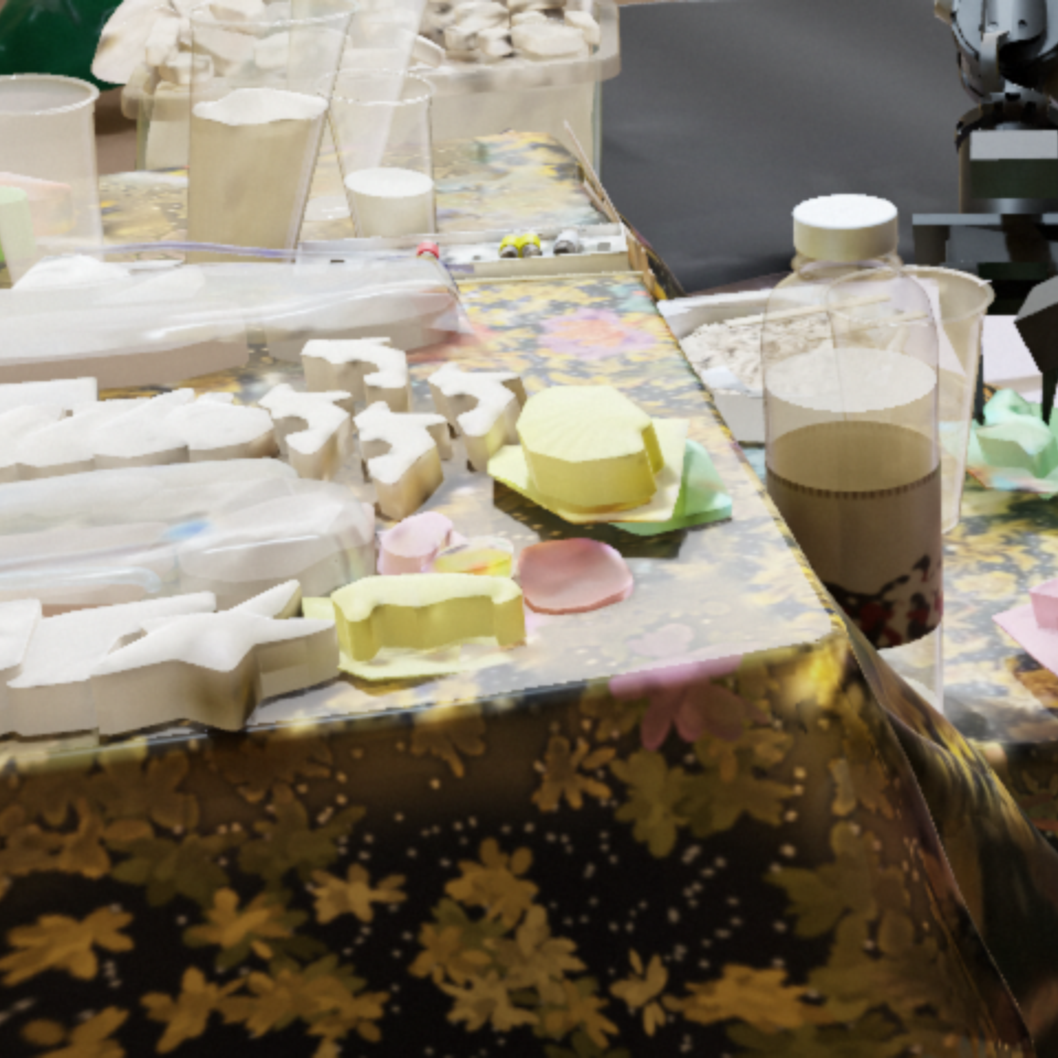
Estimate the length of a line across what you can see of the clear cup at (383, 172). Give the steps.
Actual span ≈ 8.7 cm
Edges: (383, 70), (383, 237)
Apparent span = 237 − 70 = 167 px
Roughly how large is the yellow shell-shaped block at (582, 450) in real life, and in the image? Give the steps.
Actual span ≈ 6.7 cm
Edges: (518, 423), (678, 491)
Apparent span = √((678 − 518)² + (491 − 423)²) = 174 px
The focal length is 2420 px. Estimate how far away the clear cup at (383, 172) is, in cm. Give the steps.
Depth = focal length × actual span ÷ apparent span = 2420 × 8.7 ÷ 167 = 126.1 cm
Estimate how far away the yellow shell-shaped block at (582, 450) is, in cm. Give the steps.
Depth = focal length × actual span ÷ apparent span = 2420 × 6.7 ÷ 174 = 93.2 cm
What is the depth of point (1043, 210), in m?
1.236
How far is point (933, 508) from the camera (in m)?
0.956
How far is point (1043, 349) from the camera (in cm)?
96.5
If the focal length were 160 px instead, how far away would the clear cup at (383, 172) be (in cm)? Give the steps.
Depth = focal length × actual span ÷ apparent span = 160 × 8.7 ÷ 167 = 8.3 cm
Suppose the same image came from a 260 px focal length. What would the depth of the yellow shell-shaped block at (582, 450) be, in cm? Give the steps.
Depth = focal length × actual span ÷ apparent span = 260 × 6.7 ÷ 174 = 10.0 cm
